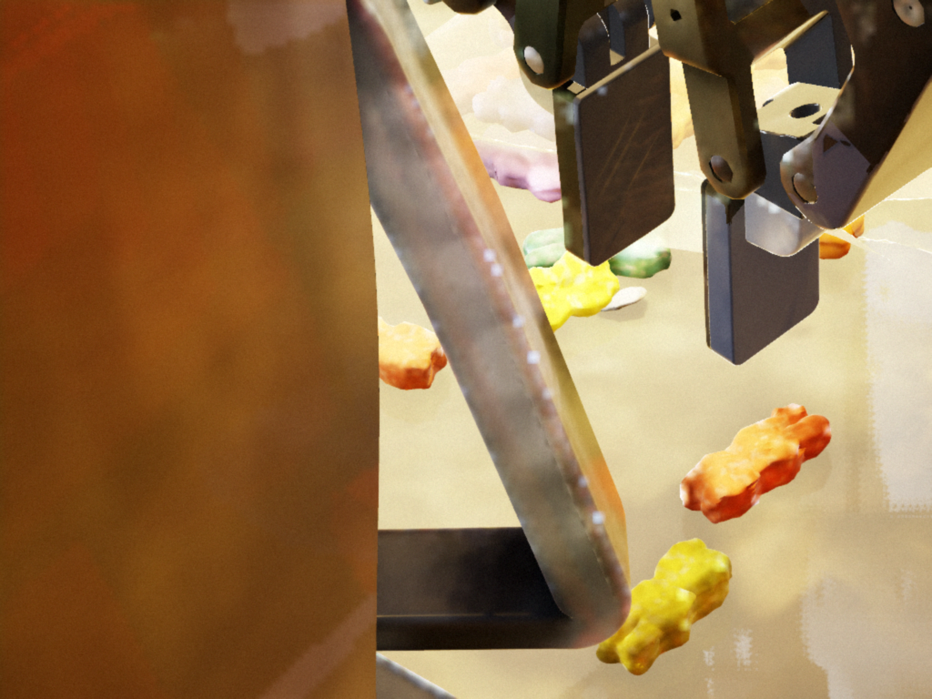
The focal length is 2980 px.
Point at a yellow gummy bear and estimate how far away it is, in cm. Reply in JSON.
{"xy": [686, 593], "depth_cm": 51.7}
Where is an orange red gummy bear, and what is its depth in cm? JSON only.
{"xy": [765, 450], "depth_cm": 54.1}
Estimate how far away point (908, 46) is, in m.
0.421
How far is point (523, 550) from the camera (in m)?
0.423
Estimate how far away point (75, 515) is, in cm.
31.6
